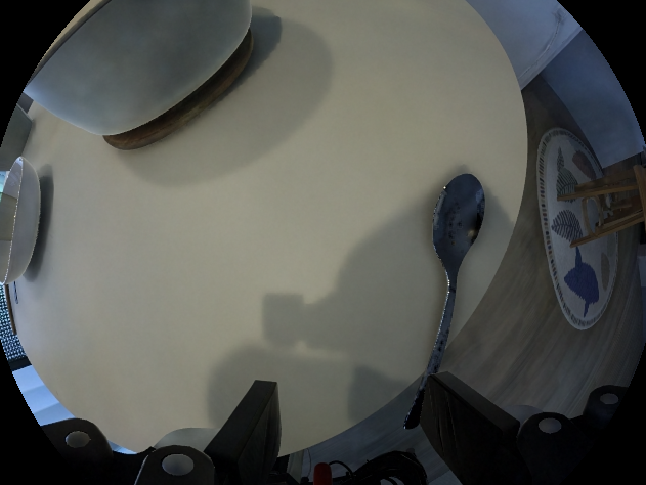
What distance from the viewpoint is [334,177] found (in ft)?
0.468

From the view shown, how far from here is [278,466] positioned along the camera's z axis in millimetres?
230

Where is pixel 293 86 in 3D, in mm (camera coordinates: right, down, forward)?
(-23, -121, 151)

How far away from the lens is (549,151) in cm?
92.5

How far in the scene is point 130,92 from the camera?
3.41 inches

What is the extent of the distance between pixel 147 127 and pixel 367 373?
0.250 meters

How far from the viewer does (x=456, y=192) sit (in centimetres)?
12.6

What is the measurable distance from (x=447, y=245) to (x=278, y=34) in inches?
9.45

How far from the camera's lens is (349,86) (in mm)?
151

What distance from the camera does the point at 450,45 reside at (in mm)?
160

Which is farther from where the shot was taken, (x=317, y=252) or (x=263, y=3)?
(x=263, y=3)

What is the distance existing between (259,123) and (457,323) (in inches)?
7.73

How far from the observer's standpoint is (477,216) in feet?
0.426

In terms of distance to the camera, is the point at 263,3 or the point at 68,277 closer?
the point at 68,277

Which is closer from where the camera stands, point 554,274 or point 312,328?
point 312,328

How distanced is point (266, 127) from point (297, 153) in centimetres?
3.3

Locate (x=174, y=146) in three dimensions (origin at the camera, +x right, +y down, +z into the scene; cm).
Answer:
(-11.7, -7.5, 14.6)
